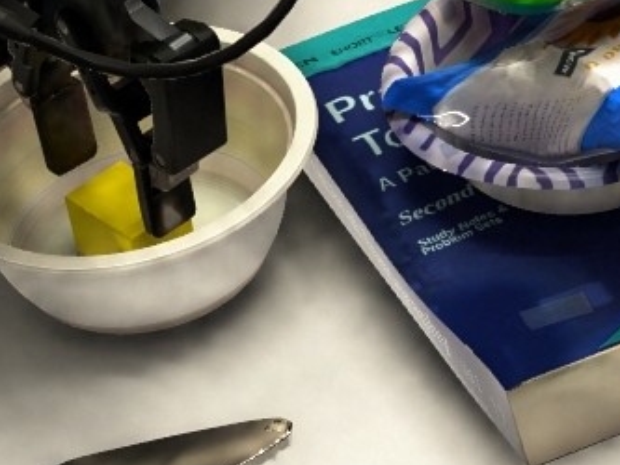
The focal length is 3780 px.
### Between the point at 67,56 and the point at 92,343, which is at greater depth?
the point at 92,343

### Estimate how far from the lens the point at 26,175 is. A rough figure will do. Write numbers in words.
one hundred fifty-three centimetres

### Is the point at 414,142 nearer than 300 centimetres to the camera or not? Yes or no?
yes

### From this vantage point, how far off is the point at 71,411? A rough figure will do. Write numbers in words.
one hundred forty-five centimetres

